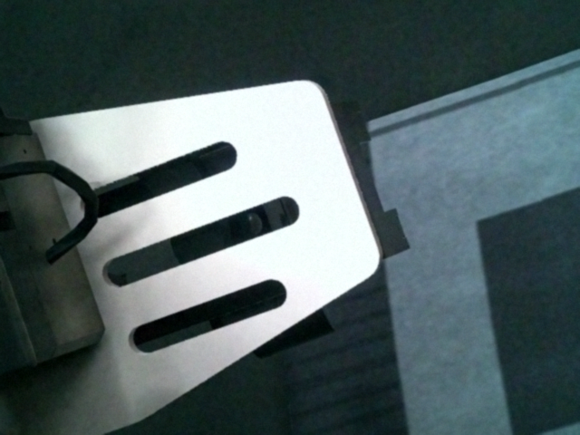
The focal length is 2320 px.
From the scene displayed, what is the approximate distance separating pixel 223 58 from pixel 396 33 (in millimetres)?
57

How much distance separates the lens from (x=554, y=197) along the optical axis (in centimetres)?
61.5

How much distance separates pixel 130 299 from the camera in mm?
480

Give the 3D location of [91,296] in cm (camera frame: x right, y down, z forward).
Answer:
(-4.1, 1.6, 47.9)

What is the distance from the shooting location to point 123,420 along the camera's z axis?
48.3 centimetres

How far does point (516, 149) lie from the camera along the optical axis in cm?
62.7

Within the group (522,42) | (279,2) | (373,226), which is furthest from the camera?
(279,2)

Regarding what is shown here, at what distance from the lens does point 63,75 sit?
0.724 metres

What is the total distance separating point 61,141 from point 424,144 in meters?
0.180

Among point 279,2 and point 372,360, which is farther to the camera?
point 279,2

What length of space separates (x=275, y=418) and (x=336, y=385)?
25mm

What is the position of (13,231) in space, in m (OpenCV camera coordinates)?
(-0.054, 0.003, 0.454)

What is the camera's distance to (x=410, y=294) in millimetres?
620

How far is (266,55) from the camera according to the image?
0.692 meters

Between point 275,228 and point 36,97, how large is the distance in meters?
0.239

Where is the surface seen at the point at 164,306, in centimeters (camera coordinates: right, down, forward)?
(-2.6, 1.8, 47.8)

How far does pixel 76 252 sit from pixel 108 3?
26.1cm

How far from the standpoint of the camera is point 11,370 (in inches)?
17.26

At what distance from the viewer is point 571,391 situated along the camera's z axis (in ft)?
1.922

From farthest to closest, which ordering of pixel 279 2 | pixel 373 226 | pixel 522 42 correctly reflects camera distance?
1. pixel 279 2
2. pixel 522 42
3. pixel 373 226

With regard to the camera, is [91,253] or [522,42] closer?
[91,253]

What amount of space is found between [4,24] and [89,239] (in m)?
0.276

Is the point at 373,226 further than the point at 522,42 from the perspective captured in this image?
No
